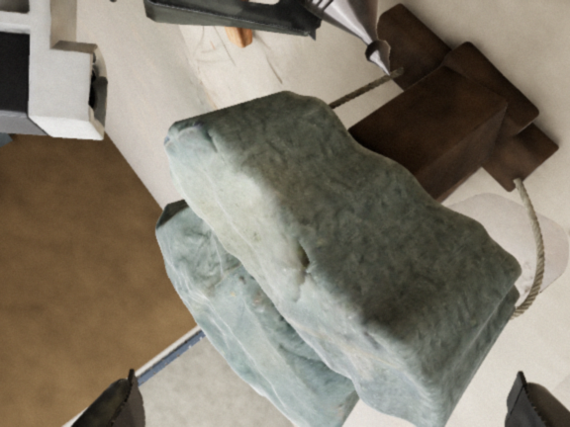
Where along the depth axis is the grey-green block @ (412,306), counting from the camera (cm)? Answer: 28.8 cm
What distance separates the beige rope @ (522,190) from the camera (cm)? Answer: 43.7 cm
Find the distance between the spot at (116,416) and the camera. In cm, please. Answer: 8.7 cm
